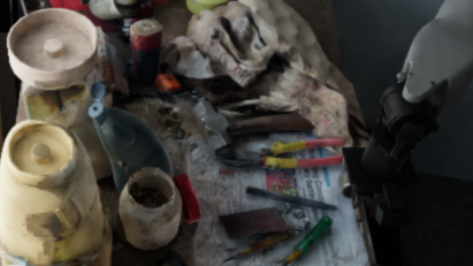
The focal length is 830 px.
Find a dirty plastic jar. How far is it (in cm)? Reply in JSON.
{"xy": [138, 220], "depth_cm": 120.1}
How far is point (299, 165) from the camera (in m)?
1.38
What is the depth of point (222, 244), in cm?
128.3
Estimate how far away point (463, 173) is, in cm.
239.0
